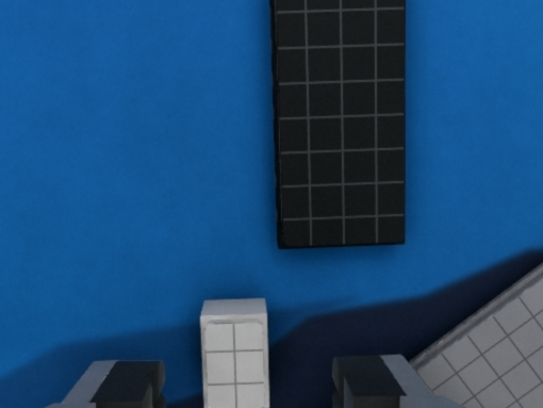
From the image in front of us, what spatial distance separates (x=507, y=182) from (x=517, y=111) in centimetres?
1.8

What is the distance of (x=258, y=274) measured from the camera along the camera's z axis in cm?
10.0

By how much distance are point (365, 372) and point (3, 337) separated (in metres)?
0.091

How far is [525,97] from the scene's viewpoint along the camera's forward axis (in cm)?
9.9

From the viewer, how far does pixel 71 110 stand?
9.1 cm

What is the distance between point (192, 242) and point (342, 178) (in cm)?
4.1

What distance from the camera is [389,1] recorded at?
0.088m

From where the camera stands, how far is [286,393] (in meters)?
0.105

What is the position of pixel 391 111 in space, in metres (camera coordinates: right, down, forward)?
(0.028, -0.022, 0.091)

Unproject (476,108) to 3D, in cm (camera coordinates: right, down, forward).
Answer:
(5.1, -2.4, 9.8)

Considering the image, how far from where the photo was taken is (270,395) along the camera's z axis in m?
0.105

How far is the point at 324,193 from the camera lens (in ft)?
0.304

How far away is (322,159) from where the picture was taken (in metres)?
0.092

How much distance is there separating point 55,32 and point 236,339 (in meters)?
0.085
